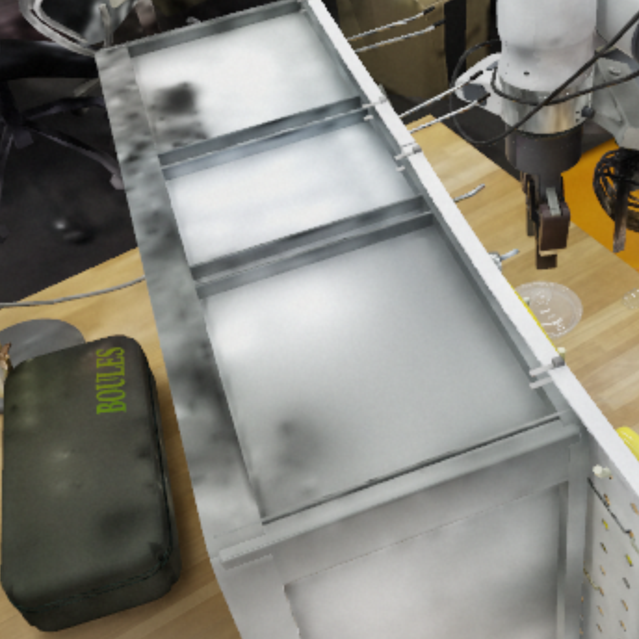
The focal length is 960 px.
The dark green case at (56, 409) vs the surface at (424, 333): is the first one nearer the camera? (yes/no)
No

Which is more close to camera, the surface at (136, 411) or the surface at (320, 114)?
The surface at (320, 114)

Looking at this photo, is the surface at (619, 355) or the pegboard at (298, 186) farther from where the picture was taken?
The surface at (619, 355)

I'd like the distance from the camera to the surface at (292, 162). Answer in millimeters.
Around 747 millimeters

What's the camera depth reading for the surface at (625, 430), in millimeters?
Around 539 millimeters

distance from the pegboard at (298, 186) to the dark green case at (56, 409), in millimeters?
Around 447 millimeters

Let me know the depth of the surface at (569, 151). Answer in millimeters.
Around 915 millimeters

Distance, the surface at (569, 151) to the surface at (625, 430), in millimeters?
Around 443 millimeters

